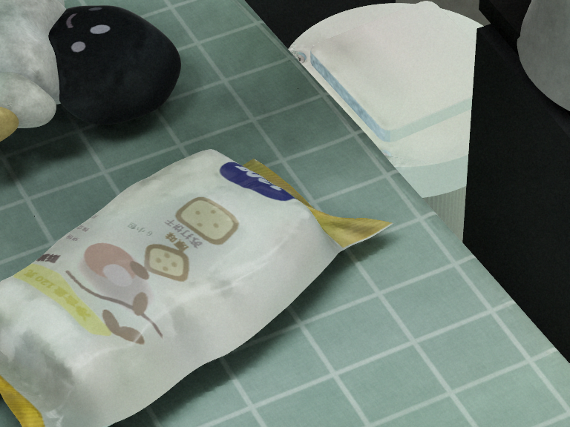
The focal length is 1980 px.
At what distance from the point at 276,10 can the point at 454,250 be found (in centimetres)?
59.7

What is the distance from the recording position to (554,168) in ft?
3.820

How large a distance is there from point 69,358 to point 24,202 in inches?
6.46

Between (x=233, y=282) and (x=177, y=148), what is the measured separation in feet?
0.499

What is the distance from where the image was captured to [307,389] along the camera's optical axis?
3.288 ft

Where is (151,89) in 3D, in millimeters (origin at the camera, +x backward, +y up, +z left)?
(-1119, 70, 75)

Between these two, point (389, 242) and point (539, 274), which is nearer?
point (389, 242)

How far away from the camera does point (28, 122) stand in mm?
1088

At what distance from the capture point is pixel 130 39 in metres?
1.120

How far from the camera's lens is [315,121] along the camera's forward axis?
1142 mm

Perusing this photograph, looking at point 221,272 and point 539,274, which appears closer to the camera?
point 221,272

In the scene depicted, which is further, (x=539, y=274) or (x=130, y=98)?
(x=539, y=274)

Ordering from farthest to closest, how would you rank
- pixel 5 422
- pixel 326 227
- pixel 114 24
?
pixel 114 24 > pixel 326 227 > pixel 5 422

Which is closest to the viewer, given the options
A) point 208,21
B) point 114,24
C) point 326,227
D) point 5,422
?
point 5,422

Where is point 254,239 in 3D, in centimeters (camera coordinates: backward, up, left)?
(-101.5, -1.3, 1.6)

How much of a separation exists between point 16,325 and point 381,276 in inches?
7.91

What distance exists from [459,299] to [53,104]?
24.9 centimetres

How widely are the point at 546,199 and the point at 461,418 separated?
23.9 cm

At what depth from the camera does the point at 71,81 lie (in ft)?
3.614

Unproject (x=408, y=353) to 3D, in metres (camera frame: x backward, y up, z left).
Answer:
(-1.018, -0.072, -0.063)

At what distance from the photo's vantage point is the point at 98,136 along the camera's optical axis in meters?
1.137

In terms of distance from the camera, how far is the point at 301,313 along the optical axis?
1.038 meters

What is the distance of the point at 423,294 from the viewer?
1.046 meters
